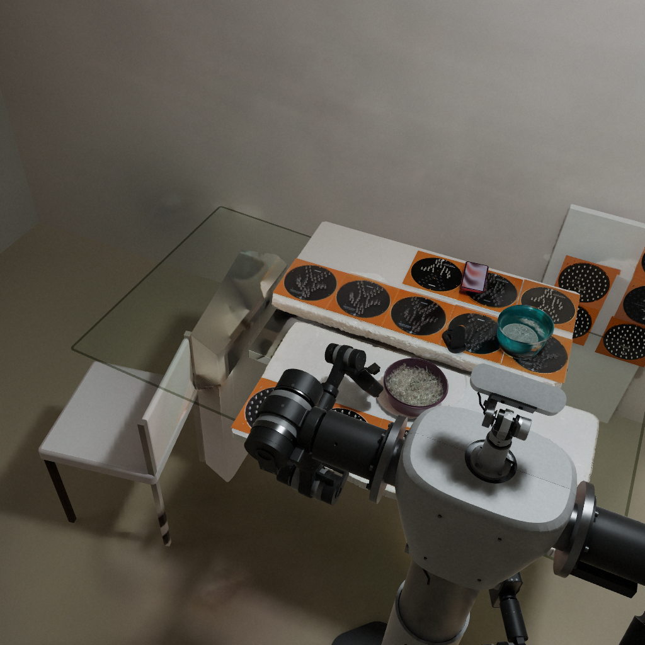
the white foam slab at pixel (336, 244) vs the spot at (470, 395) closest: the spot at (470, 395)
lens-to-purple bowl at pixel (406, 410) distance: 6.7 ft
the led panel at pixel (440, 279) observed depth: 8.2 ft
